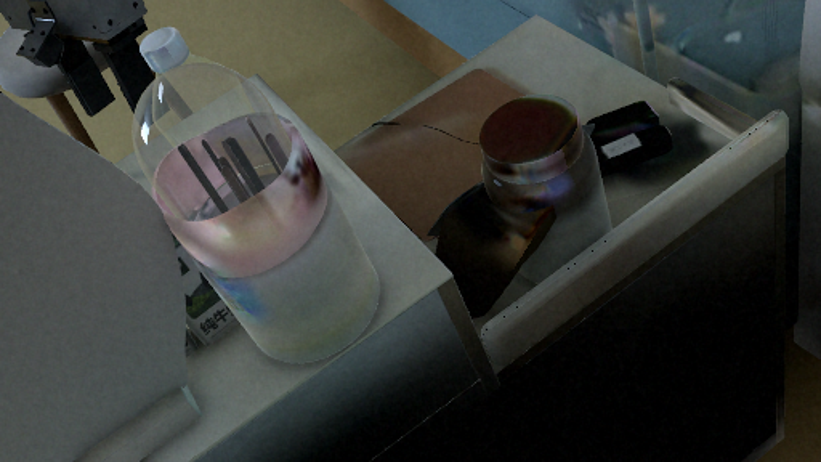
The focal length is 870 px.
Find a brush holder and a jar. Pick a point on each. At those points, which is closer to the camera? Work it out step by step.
Brush holder: pixel (319, 315), depth ≈ 63.4 cm
Jar: pixel (529, 178), depth ≈ 74.1 cm
Comparison: 63.4 < 74.1
Answer: brush holder
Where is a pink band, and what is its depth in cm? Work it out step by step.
Location: (260, 220)
Edges: (181, 245), (317, 166)
Apparent size = sqrt((317 - 181)^2 + (245 - 166)^2) = 157 px
True size ≈ 10.5 cm
Distance = focal length * true size / apparent size = 870 * 10.5 / 157 = 58.2 cm
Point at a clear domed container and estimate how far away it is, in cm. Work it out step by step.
Location: (198, 117)
Edges: (163, 73), (247, 198)
Apparent size = sqrt((247 - 163)^2 + (198 - 73)^2) = 151 px
True size ≈ 9.3 cm
Distance = focal length * true size / apparent size = 870 * 9.3 / 151 = 53.6 cm
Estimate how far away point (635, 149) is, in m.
0.899
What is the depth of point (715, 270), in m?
0.912
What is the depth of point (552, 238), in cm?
78.5
